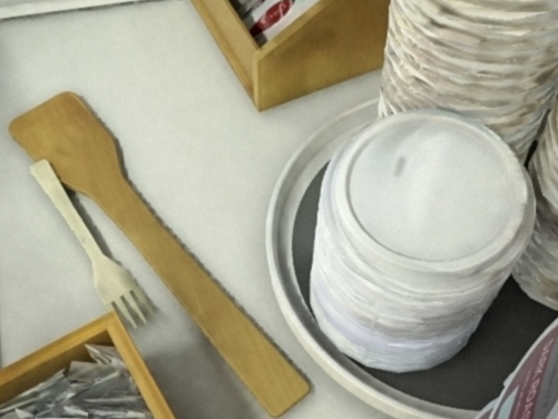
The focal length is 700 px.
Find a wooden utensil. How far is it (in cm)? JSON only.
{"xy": [66, 135], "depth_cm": 49.5}
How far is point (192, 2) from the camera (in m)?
0.57
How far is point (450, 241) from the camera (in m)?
0.30
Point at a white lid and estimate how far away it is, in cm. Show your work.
Pixel: (417, 173)
Edges: (319, 203), (535, 203)
Span in the image = 535 - 319 = 216 px
Physical span: about 9.4 cm
Depth = focal length * physical span / span in the image = 700 * 9.4 / 216 = 30.5 cm
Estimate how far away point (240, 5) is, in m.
0.53
